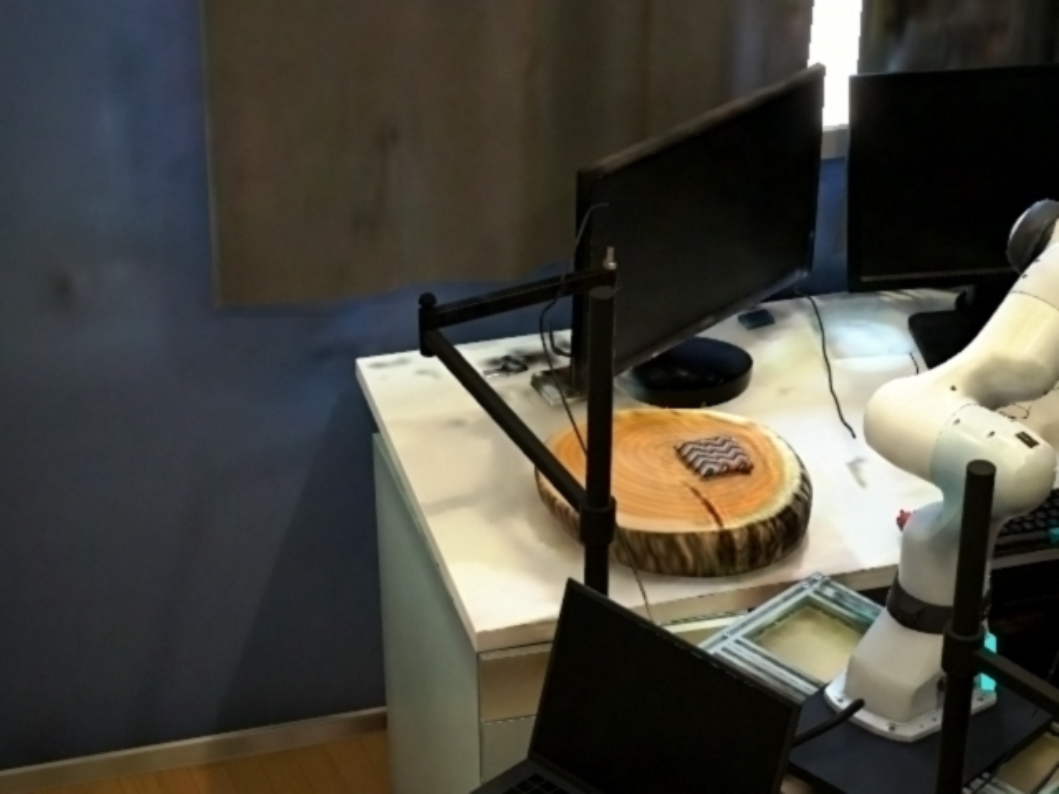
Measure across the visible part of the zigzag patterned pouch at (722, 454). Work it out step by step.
True size ≈ 8.4 cm
Edges: (685, 461), (744, 451)
Apparent size = √((744 - 685)² + (461 - 451)²) = 60 px
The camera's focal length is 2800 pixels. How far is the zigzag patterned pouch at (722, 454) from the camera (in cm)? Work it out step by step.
Distance = focal length × true size / apparent size = 2800 × 8.4 / 60 = 392.0 cm
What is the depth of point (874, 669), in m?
3.428
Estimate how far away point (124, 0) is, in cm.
393.6
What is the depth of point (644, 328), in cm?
408.3
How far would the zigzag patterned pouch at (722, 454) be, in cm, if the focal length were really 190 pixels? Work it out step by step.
Distance = focal length × true size / apparent size = 190 × 8.4 / 60 = 26.6 cm
